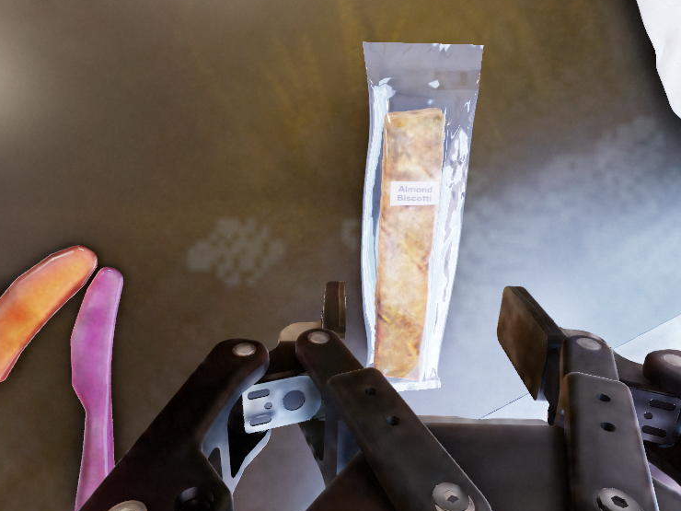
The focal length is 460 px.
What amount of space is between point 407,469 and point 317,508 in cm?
1.6

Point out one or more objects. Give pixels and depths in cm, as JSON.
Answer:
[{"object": "purple plastic knife", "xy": [108, 282], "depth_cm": 22.8}, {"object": "wrapped snack bar", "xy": [410, 100], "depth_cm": 18.4}, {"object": "orange plastic knife", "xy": [40, 303], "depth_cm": 23.1}]

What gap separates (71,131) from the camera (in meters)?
0.21

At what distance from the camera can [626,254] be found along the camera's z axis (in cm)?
22.4

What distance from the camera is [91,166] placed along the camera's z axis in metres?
0.21

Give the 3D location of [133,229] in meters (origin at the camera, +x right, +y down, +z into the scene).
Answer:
(-0.099, -0.012, 0.222)

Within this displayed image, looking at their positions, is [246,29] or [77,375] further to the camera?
[77,375]

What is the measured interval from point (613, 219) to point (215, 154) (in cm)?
18.7

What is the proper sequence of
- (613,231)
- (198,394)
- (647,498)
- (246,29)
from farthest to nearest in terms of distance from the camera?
(613,231), (246,29), (198,394), (647,498)

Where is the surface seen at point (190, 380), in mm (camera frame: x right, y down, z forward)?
(-33, 27, 102)

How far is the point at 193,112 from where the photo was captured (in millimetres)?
203

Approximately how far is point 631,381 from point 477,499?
6.9 cm

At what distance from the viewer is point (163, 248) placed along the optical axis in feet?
0.74

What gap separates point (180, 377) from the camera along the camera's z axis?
250mm

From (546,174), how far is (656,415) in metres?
0.12

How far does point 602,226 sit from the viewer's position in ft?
0.72

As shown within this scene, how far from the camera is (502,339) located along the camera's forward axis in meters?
0.17

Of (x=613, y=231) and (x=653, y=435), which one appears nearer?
(x=653, y=435)
